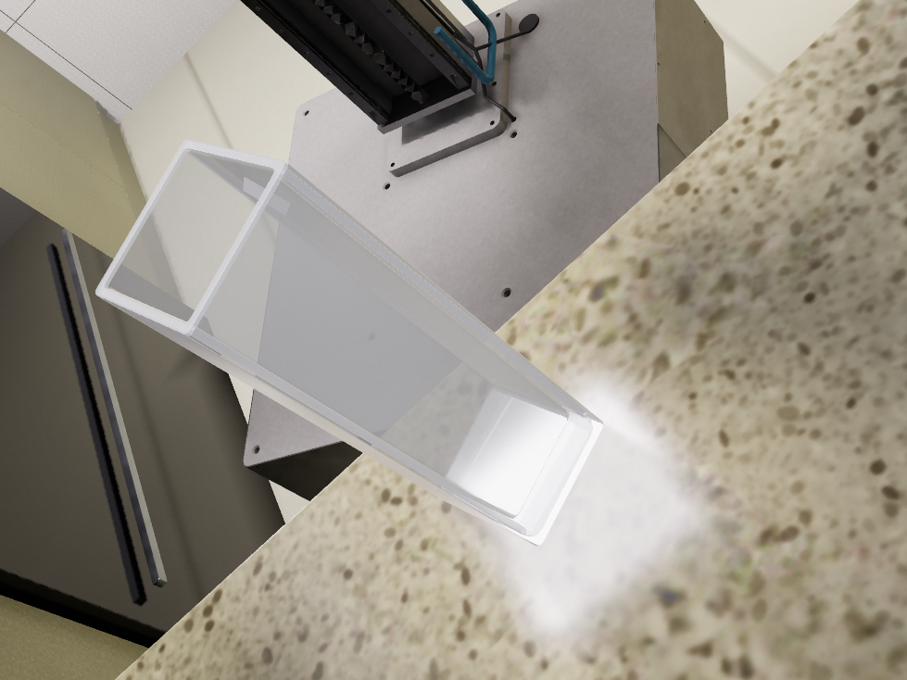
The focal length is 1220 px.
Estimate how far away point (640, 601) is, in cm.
55.0
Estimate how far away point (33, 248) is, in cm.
193.9
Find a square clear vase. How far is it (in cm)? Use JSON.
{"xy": [424, 379], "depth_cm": 51.4}
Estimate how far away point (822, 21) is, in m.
1.724
